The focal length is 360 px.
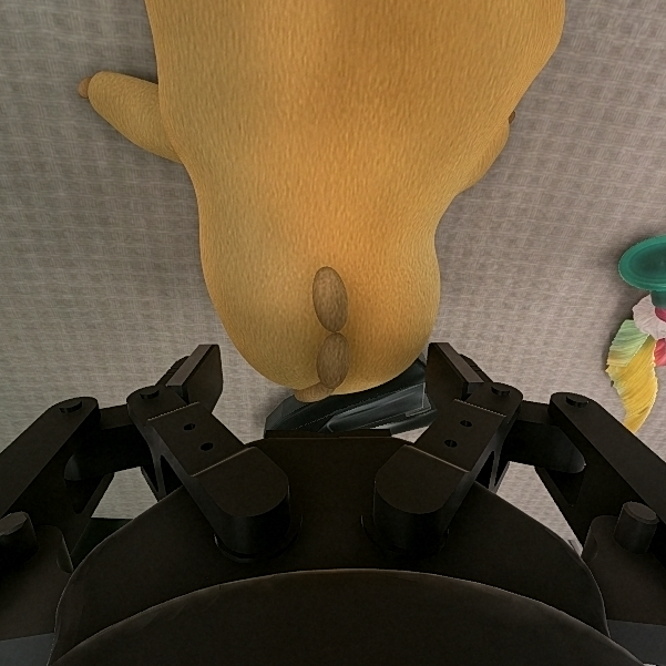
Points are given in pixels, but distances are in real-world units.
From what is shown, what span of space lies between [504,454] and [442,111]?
0.320ft

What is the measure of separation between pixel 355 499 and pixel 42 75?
0.20m

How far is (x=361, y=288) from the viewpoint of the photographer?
0.389ft

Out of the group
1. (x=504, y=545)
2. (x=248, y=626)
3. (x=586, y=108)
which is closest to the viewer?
(x=248, y=626)

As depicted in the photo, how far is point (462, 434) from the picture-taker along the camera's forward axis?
78 millimetres

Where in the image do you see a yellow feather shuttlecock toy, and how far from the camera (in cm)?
[634, 385], 24.4 cm

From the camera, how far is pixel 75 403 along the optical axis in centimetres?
9.4

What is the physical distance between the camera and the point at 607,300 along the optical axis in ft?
0.71

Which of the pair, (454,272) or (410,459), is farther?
(454,272)

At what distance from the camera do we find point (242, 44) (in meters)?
0.09

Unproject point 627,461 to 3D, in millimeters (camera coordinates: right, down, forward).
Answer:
(63, 27, 78)

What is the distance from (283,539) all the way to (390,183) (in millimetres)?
93

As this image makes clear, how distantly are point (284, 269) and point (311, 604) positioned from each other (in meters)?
0.10

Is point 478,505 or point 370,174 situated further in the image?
point 370,174

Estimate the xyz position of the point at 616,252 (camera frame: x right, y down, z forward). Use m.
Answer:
(0.156, -0.045, 0.200)

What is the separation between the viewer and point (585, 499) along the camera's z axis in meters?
0.09

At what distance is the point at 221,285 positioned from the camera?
0.408 ft

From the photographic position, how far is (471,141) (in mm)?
107
